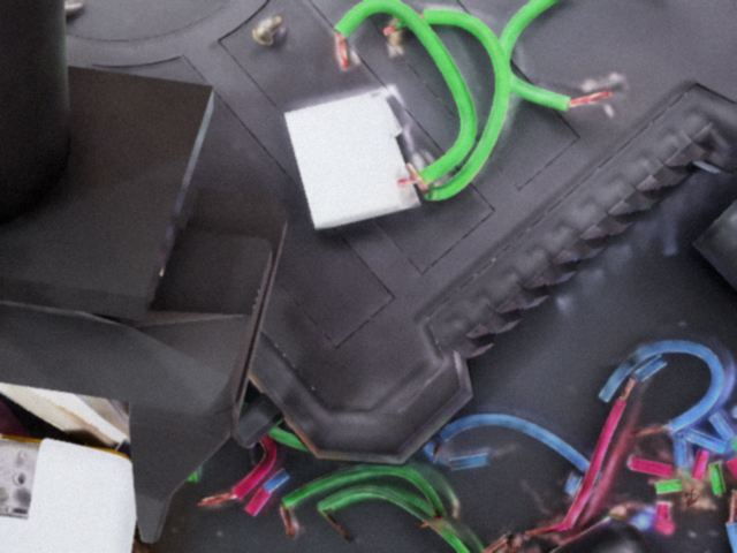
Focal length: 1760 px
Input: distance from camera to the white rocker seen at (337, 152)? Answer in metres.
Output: 0.430
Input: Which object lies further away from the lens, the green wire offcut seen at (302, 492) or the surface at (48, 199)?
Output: green wire offcut seen at (302, 492)
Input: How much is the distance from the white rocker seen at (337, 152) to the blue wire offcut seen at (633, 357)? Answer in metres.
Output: 0.112
